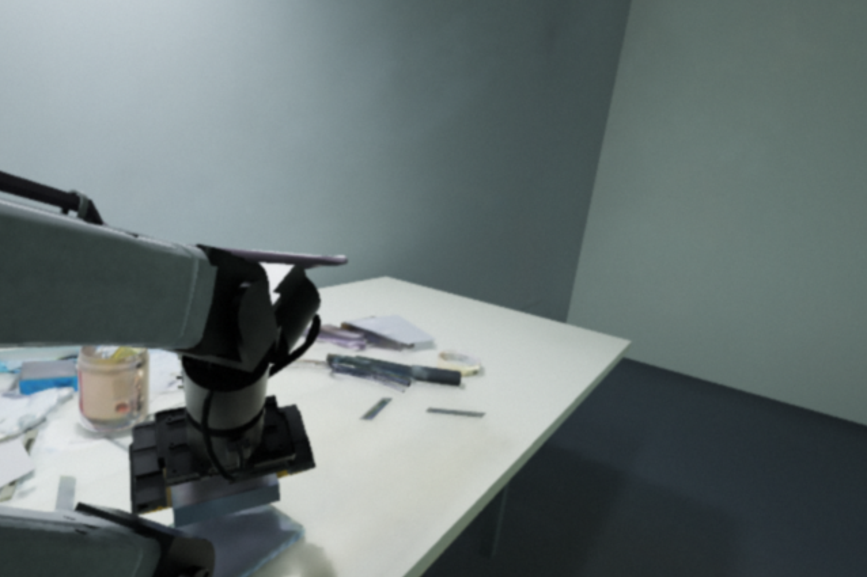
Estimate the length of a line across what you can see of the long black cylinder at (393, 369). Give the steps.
Actual size ~ 24.3 cm
Endpoints: (326, 359), (460, 379)
Size in the image = sqrt((460 - 326)**2 + (379 - 359)**2) = 135 px
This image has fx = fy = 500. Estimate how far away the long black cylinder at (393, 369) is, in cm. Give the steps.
Depth = focal length * actual size / size in the image = 500 * 24.3 / 135 = 90.0 cm
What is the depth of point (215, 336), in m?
0.276
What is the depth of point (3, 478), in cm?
52.3
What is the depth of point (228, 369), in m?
0.327
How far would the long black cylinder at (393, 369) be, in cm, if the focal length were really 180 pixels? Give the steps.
Depth = focal length * actual size / size in the image = 180 * 24.3 / 135 = 32.4 cm
